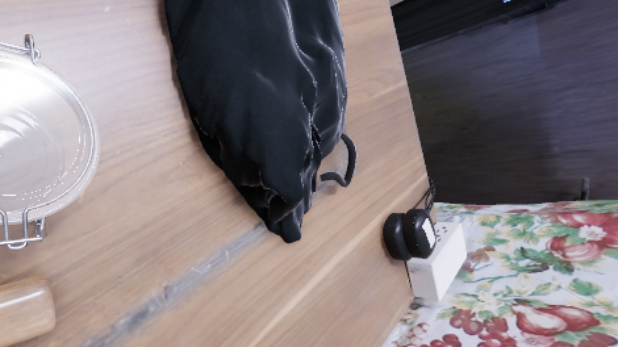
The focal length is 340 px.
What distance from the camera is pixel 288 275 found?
1.225 feet

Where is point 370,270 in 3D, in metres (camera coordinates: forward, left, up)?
(0.498, -0.085, -0.141)

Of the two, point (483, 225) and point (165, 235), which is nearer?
point (165, 235)

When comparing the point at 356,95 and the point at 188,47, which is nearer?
the point at 188,47

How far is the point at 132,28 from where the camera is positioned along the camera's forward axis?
263 mm

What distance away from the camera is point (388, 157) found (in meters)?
0.558

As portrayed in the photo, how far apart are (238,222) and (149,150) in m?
0.111

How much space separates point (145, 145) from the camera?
0.860ft

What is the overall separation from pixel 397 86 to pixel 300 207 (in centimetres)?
32.4

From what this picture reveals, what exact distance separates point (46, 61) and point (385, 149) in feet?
1.479

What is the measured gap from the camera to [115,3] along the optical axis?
0.254m

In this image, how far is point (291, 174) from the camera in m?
0.301

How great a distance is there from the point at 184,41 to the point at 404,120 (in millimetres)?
420

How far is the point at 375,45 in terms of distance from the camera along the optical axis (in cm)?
54.9

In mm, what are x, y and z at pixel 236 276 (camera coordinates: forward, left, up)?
(319, 72, -101)

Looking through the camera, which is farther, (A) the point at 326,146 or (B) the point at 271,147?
(A) the point at 326,146

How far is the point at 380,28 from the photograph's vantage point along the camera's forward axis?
0.564 metres
